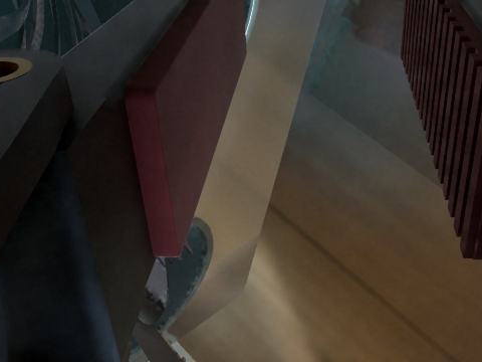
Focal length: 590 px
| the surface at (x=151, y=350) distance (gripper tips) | 0.207 m. |
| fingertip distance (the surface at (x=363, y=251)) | 0.348 m. |
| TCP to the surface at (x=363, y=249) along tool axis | 0.238 m. |
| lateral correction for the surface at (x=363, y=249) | Right. |
